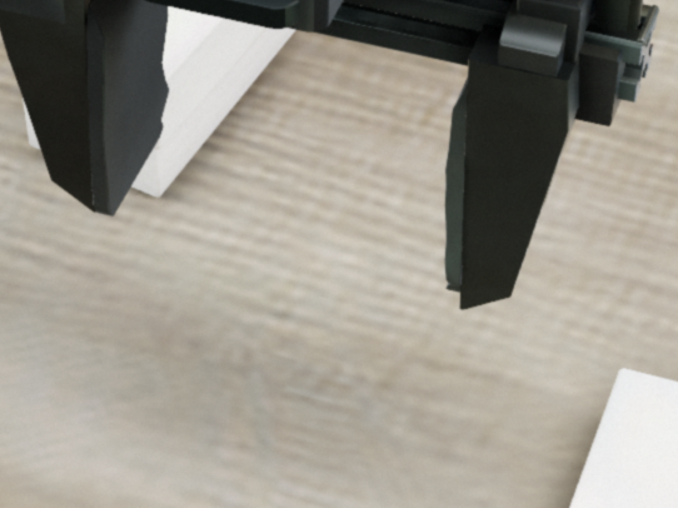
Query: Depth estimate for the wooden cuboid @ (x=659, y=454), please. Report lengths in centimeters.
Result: ~41.8 cm
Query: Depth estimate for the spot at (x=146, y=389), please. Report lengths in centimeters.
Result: ~44.8 cm
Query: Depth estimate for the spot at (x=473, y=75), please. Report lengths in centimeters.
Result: ~35.6 cm
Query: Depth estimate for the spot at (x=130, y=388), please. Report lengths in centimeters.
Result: ~44.8 cm
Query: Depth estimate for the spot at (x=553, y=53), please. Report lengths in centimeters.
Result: ~35.0 cm
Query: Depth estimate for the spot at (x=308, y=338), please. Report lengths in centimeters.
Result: ~45.5 cm
